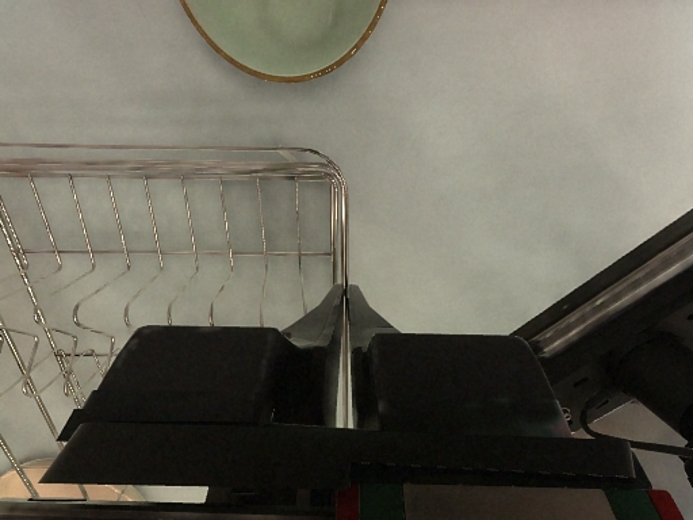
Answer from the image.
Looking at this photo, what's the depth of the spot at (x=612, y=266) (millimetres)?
278 mm
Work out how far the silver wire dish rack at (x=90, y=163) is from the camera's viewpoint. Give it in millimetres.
158 mm
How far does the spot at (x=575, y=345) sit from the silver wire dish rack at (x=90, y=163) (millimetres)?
434 mm
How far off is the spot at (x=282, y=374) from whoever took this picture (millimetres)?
38 mm
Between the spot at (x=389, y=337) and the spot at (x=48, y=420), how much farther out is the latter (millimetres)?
231 mm
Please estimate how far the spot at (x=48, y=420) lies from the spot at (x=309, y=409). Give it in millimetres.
371 mm
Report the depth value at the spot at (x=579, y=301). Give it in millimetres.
293 mm
